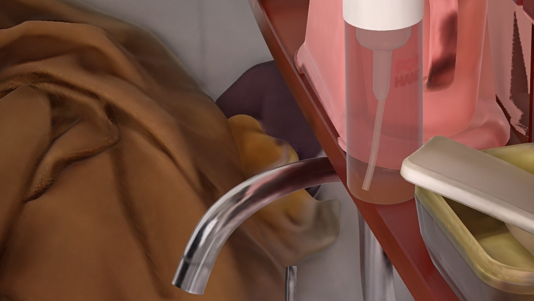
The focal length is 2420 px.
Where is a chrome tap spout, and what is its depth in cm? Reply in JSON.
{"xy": [211, 232], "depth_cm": 148.2}
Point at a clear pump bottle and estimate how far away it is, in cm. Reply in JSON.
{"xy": [386, 100], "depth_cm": 134.0}
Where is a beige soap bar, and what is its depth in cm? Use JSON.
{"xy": [490, 180], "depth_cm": 126.2}
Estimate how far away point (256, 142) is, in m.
1.899
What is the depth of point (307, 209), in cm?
187.6
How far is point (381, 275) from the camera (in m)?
1.578
